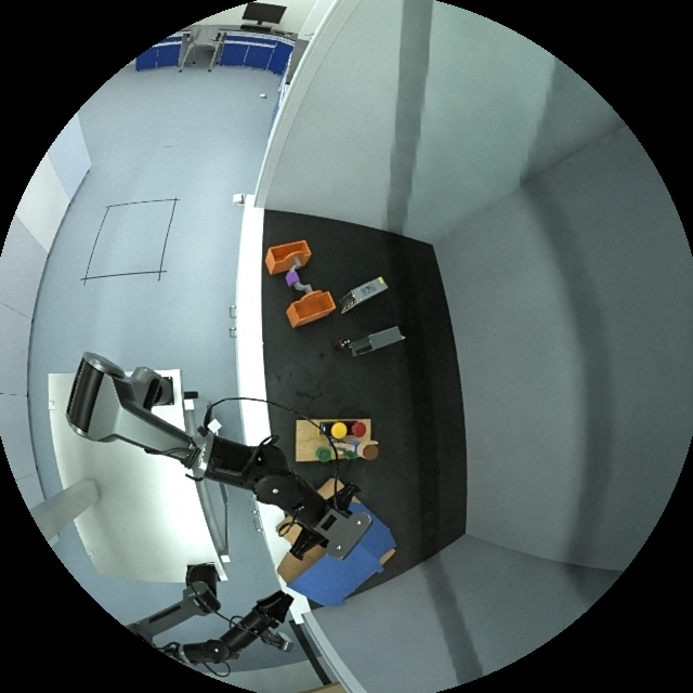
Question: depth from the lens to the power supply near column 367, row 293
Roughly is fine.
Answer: 67 centimetres.

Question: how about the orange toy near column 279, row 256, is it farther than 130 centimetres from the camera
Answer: No.

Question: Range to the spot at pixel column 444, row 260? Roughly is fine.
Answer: 97 centimetres.

